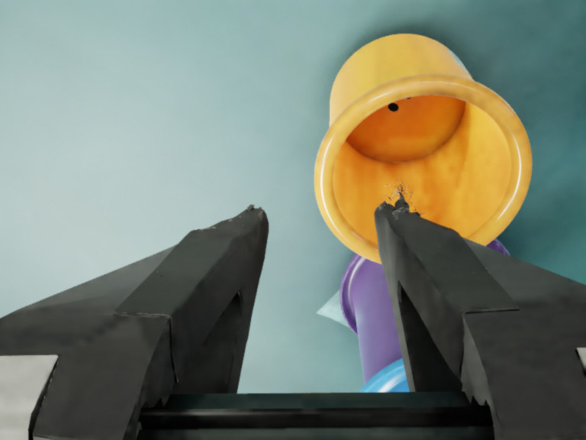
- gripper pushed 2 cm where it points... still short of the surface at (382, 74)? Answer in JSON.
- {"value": true}
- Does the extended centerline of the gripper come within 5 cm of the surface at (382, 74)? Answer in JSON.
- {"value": true}
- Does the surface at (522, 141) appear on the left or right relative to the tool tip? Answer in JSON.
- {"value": "right"}
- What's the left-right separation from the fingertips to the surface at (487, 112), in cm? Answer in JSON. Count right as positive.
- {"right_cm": 4.3}
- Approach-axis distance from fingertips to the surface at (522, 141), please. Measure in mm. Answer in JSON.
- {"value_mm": 20}
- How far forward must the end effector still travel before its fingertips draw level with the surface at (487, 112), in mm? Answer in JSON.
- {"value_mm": 21}
